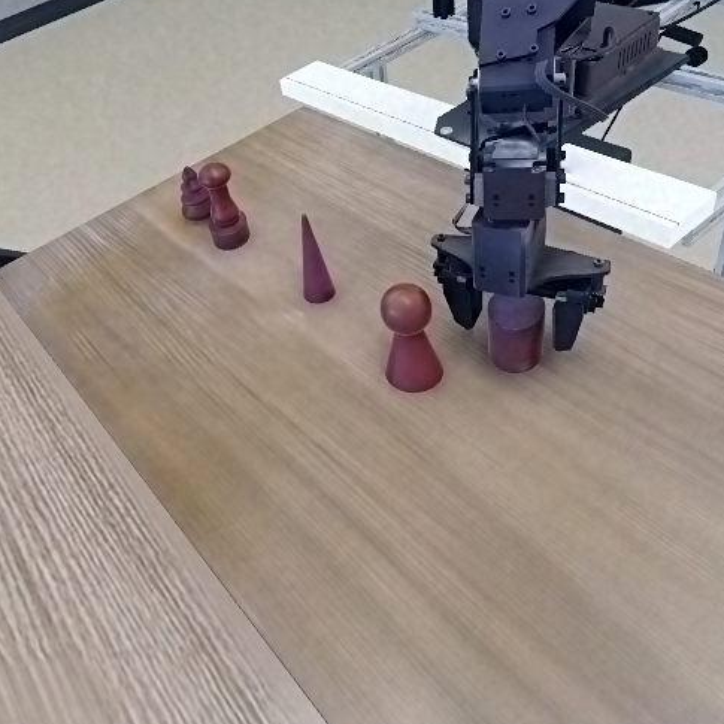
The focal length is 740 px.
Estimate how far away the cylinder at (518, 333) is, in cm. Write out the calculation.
Actual span ≈ 3.4 cm
Edges: (488, 333), (544, 333)
Span in the image = 544 − 488 = 56 px
Distance = focal length × actual span / span in the image = 740 × 3.4 / 56 = 44.9 cm
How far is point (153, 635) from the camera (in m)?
0.256
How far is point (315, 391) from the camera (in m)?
0.496
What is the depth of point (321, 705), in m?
0.345
